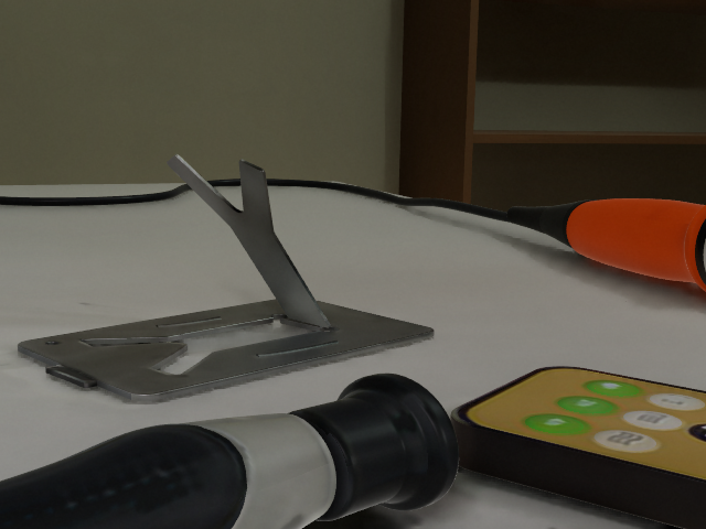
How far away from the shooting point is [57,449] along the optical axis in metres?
0.146

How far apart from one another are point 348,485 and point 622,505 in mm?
40

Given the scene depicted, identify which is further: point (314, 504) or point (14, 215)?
point (14, 215)

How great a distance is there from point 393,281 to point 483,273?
34 millimetres

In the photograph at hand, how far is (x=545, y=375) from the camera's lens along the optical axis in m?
0.163

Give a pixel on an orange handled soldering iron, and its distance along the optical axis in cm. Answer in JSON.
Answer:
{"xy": [640, 229], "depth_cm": 29.0}

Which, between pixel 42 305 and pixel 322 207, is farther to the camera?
pixel 322 207

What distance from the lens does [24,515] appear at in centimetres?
8.8

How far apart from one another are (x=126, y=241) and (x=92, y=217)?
78 mm

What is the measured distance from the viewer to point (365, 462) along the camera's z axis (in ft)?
0.358

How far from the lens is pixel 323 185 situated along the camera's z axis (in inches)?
23.29

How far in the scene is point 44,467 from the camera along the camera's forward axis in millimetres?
97

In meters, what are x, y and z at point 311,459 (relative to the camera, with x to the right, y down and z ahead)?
(-0.005, 0.022, 0.107)

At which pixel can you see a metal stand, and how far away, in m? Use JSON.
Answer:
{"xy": [100, 366], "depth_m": 0.185}

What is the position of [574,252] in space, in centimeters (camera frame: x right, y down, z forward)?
(8.2, -0.4, 35.5)

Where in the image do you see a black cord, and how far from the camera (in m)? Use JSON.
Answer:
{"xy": [185, 187], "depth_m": 0.549}

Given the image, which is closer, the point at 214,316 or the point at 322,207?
the point at 214,316

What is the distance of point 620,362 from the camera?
8.00 inches

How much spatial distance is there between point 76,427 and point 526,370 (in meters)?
0.089

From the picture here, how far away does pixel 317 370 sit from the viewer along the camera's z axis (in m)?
0.192
